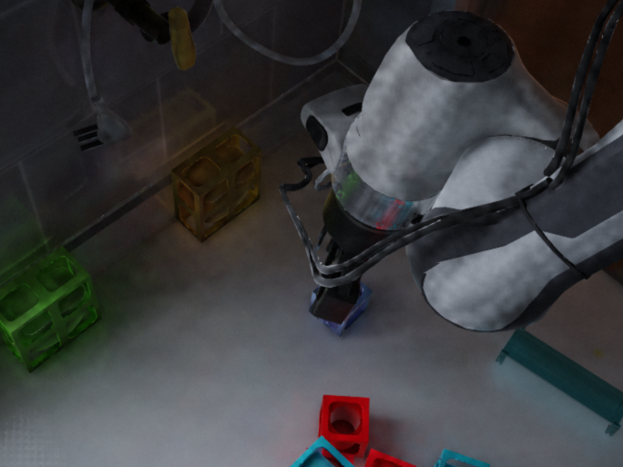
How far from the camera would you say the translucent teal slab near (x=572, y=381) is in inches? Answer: Approx. 35.8 in.
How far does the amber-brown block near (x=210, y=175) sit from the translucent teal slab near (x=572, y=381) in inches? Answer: Approx. 17.1 in.
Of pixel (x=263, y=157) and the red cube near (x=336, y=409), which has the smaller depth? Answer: The red cube near (x=336, y=409).
